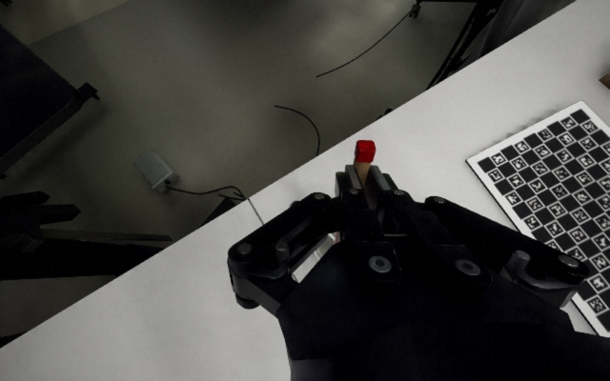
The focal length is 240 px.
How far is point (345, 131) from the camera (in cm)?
122.7
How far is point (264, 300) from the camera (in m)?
0.082
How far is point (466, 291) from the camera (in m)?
0.068
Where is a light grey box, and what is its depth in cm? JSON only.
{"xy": [153, 173], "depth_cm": 110.6}
